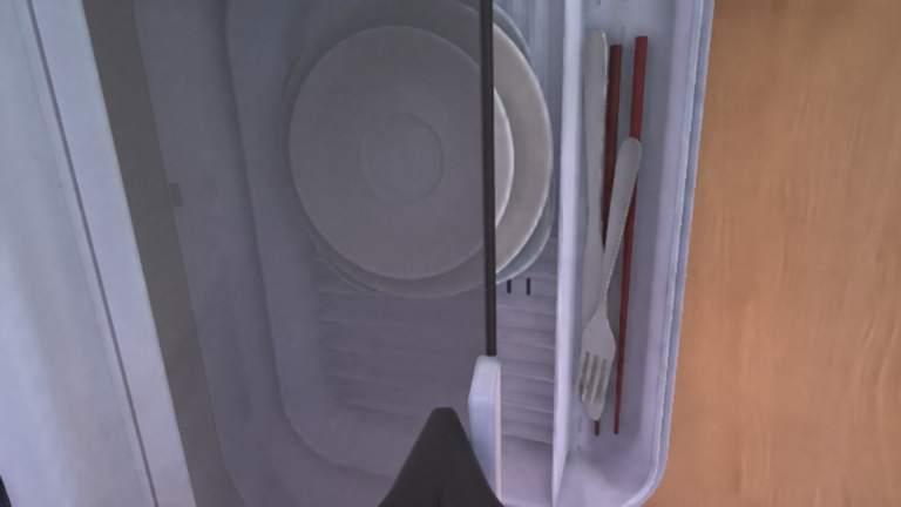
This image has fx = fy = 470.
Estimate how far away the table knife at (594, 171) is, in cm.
27.7
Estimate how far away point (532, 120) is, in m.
0.254
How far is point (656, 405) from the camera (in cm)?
26.4
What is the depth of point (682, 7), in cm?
22.9
